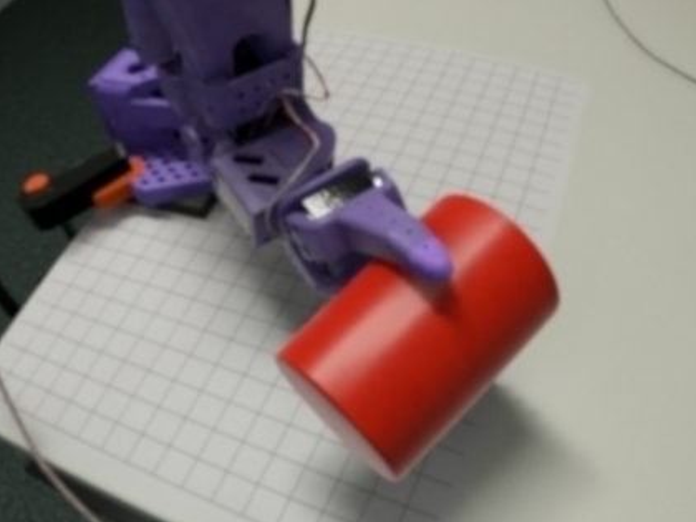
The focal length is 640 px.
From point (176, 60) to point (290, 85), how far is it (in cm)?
7.4

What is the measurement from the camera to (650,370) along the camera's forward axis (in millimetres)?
315

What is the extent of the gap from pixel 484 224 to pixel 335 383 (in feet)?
0.264

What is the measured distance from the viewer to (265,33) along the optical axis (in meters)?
0.280

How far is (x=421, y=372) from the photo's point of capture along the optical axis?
210 millimetres

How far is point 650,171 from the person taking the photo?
412mm

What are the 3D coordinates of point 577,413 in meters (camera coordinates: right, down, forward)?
(0.117, 0.072, 0.302)

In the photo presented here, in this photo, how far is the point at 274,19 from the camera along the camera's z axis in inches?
10.82

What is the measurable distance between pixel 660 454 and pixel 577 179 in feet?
0.631

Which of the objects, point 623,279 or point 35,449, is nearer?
point 35,449

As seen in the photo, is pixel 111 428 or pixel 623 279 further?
pixel 623 279

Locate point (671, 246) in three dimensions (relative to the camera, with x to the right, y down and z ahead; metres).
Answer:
(0.203, -0.017, 0.369)

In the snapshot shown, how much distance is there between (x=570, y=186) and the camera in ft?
1.325

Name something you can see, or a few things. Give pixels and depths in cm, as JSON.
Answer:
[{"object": "red cylinder", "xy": [377, 357], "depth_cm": 20.9}, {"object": "clamp", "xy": [53, 207], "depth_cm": 38.0}]

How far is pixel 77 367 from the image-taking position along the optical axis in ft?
1.111

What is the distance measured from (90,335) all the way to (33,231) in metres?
1.310

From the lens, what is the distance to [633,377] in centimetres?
31.3

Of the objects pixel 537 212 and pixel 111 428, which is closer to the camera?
pixel 111 428
